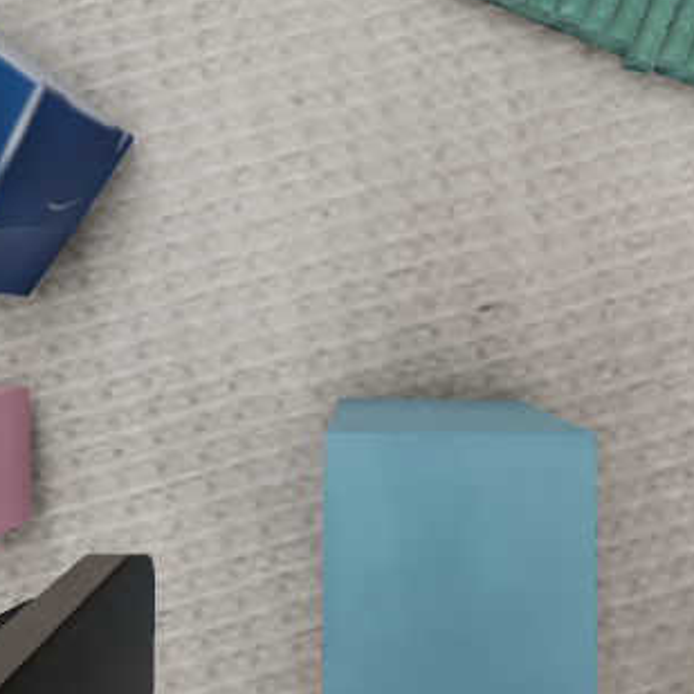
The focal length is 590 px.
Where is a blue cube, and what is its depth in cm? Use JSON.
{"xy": [445, 580], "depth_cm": 10.9}
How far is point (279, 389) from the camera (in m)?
0.161
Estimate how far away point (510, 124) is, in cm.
16.3
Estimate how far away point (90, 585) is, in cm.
6.1
